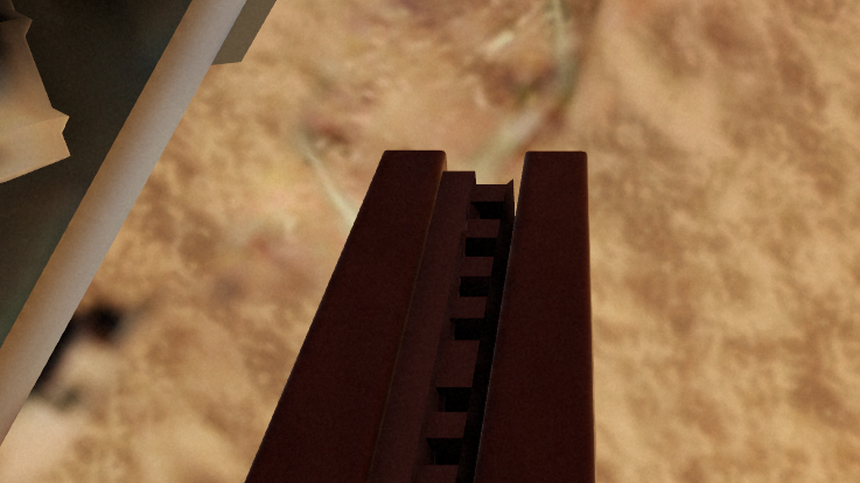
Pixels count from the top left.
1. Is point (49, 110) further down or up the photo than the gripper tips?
In the photo, point (49, 110) appears further up.
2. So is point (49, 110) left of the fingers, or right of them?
Easy: left.
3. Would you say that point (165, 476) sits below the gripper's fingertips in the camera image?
Yes.
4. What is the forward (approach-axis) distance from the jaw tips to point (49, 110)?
It's 12.0 centimetres.
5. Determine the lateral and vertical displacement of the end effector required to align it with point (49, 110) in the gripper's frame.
Move 7.8 centimetres to the left and 5.2 centimetres down.
